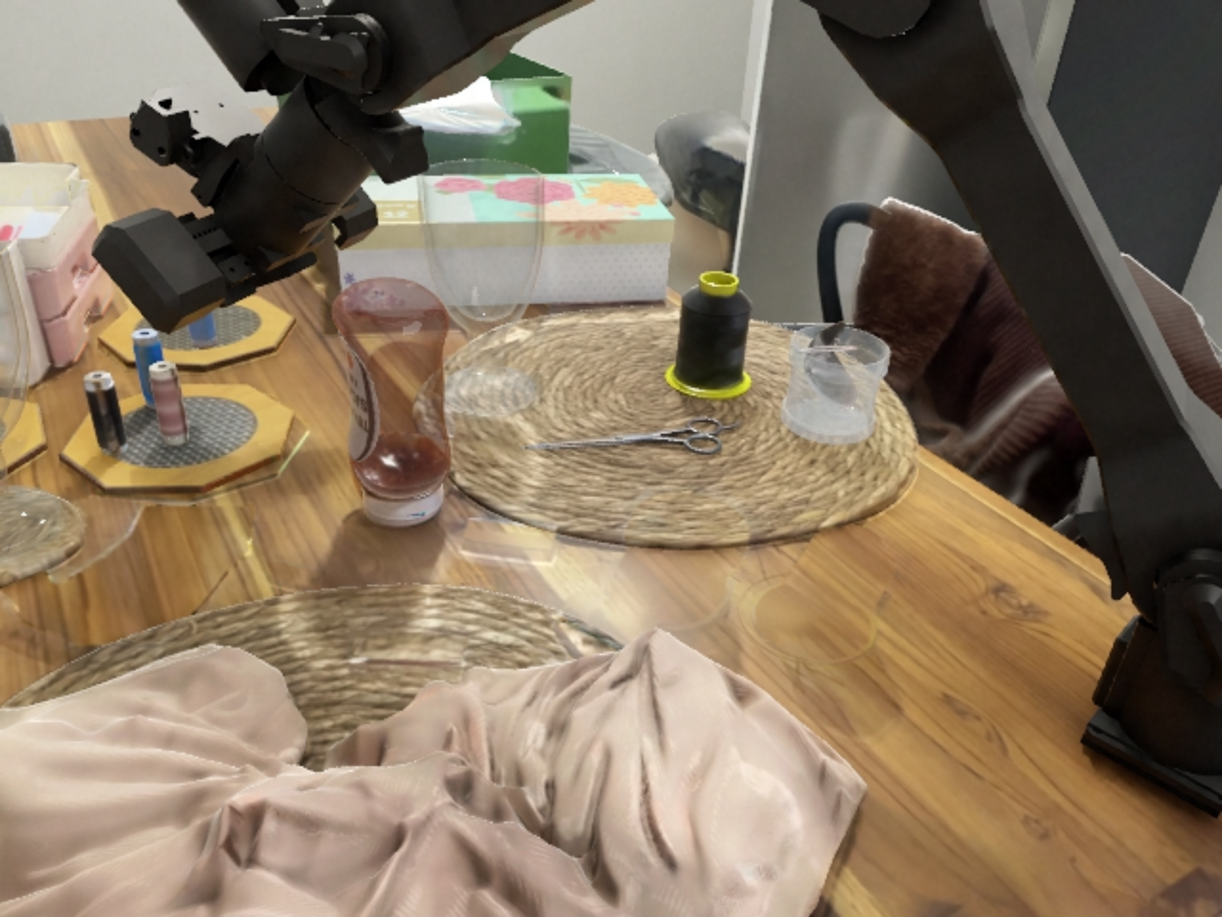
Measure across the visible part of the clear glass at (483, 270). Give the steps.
Physical span ≈ 17.7 cm
Opposite edges: (479, 158), (489, 414)
Apparent span = √((489 - 479)² + (414 - 158)²) = 256 px
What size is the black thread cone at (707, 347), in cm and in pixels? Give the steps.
Physical span ≈ 9.4 cm
Opposite edges: (706, 399), (710, 271)
Apparent span = √((710 - 706)² + (399 - 271)²) = 128 px
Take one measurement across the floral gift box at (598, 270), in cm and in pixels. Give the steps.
Physical span ≈ 5.2 cm
Opposite edges: (598, 244), (600, 301)
Apparent span = √((600 - 598)² + (301 - 244)²) = 57 px
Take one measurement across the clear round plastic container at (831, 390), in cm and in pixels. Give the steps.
Physical span ≈ 6.1 cm
Opposite edges: (788, 379), (878, 390)
Apparent span = √((878 - 788)² + (390 - 379)²) = 91 px
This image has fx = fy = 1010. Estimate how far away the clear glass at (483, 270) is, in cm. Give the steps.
Depth = focal length × physical span / apparent span = 1010 × 17.7 / 256 = 69.8 cm
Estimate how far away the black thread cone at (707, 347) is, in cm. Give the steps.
Depth = focal length × physical span / apparent span = 1010 × 9.4 / 128 = 74.2 cm
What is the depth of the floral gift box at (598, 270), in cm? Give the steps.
Depth = focal length × physical span / apparent span = 1010 × 5.2 / 57 = 92.1 cm
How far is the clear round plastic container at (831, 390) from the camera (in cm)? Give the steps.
Depth = focal length × physical span / apparent span = 1010 × 6.1 / 91 = 67.7 cm
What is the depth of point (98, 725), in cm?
41.1
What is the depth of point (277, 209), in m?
0.56
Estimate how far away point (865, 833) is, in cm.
43.0
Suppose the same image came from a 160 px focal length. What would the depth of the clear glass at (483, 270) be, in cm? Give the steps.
Depth = focal length × physical span / apparent span = 160 × 17.7 / 256 = 11.1 cm
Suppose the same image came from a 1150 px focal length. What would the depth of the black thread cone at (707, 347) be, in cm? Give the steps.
Depth = focal length × physical span / apparent span = 1150 × 9.4 / 128 = 84.5 cm
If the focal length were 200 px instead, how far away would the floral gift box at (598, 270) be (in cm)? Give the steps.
Depth = focal length × physical span / apparent span = 200 × 5.2 / 57 = 18.2 cm
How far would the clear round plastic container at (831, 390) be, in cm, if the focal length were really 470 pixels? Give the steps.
Depth = focal length × physical span / apparent span = 470 × 6.1 / 91 = 31.5 cm
